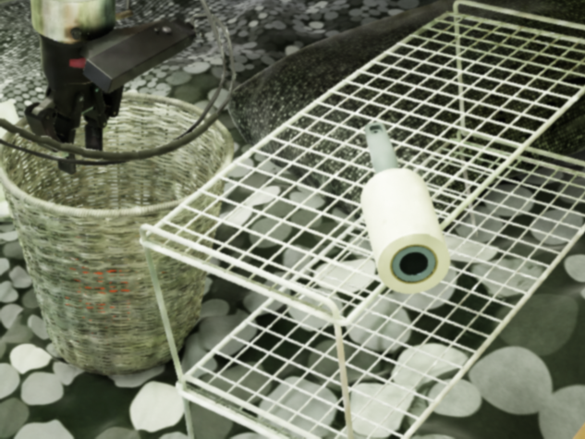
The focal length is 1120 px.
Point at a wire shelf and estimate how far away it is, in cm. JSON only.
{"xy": [178, 255], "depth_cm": 102.3}
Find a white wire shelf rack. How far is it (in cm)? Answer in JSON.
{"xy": [409, 432], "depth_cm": 105.8}
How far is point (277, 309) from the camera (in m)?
1.45
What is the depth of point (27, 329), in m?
1.45
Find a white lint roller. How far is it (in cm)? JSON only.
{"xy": [422, 249], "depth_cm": 91.2}
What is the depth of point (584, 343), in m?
1.33
